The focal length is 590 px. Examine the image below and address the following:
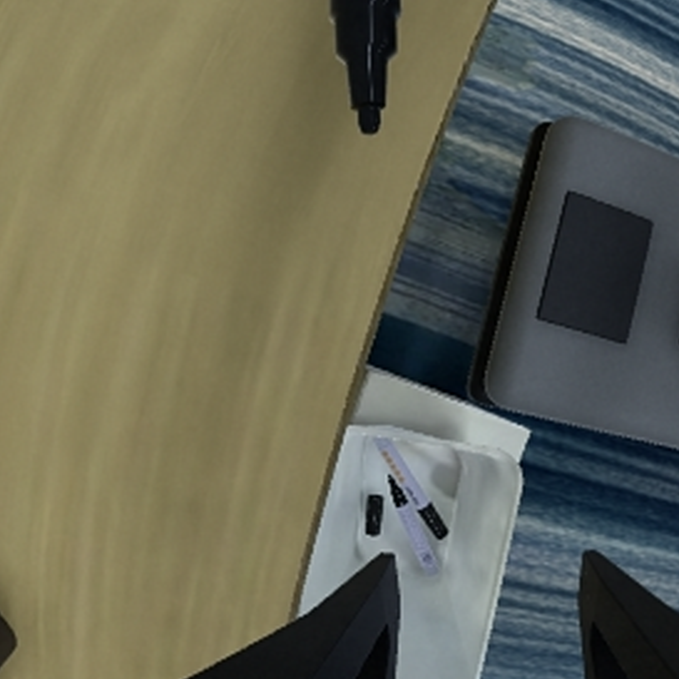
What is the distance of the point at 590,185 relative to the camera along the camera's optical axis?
799mm

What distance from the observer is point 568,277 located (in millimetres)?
796

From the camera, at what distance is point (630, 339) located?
0.80m

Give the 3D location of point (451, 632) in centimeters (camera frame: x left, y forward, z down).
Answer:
(-9.5, 49.8, 27.4)

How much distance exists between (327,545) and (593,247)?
0.58 m

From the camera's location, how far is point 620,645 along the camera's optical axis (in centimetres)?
6.9

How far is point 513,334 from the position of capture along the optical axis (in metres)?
0.81

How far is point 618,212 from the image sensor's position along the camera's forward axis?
0.79m

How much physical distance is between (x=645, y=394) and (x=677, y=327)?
0.12 meters

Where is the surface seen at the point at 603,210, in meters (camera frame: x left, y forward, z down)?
(-0.378, 0.793, -0.198)

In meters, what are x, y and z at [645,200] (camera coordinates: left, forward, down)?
(-0.454, 0.798, -0.224)

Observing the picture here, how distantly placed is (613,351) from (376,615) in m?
0.82

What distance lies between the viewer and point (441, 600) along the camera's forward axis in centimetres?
55.3

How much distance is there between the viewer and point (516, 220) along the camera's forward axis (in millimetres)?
897

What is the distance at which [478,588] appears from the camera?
45.2cm
